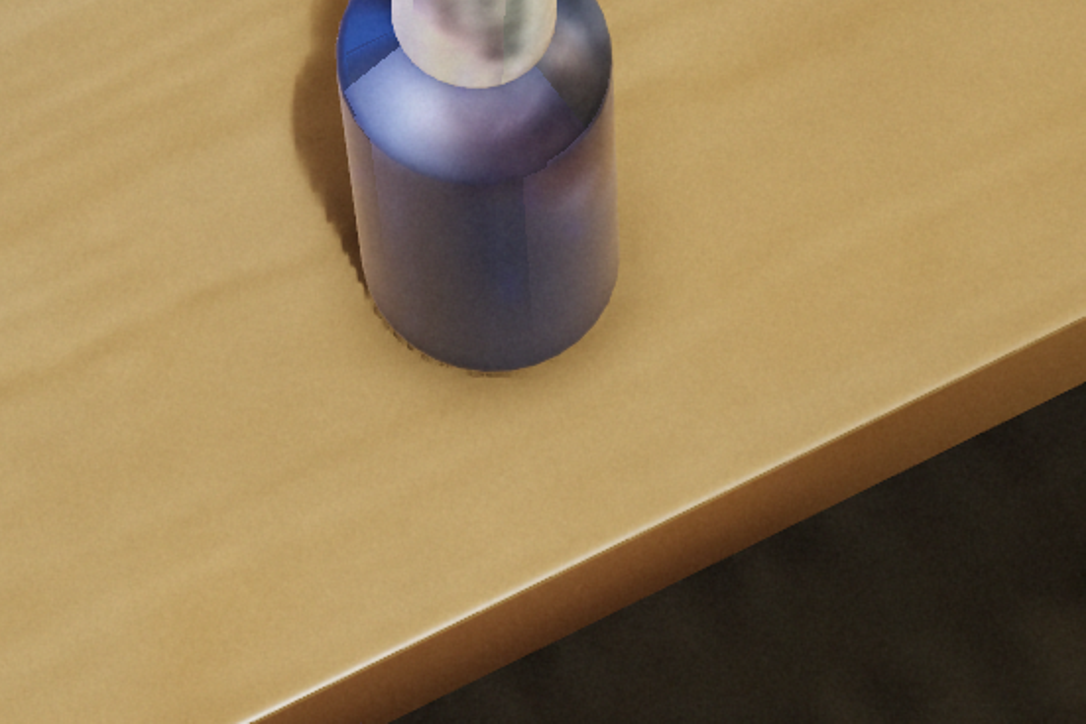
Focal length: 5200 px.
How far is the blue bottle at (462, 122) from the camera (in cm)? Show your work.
True size: about 3.4 cm
Edges: (344, 127), (615, 117)
Apparent size = sqrt((615 - 344)^2 + (127 - 117)^2) = 271 px
Depth = focal length * true size / apparent size = 5200 * 3.4 / 271 = 65.2 cm
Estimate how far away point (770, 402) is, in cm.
70.8
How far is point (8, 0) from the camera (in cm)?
73.5
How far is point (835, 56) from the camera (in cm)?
72.7
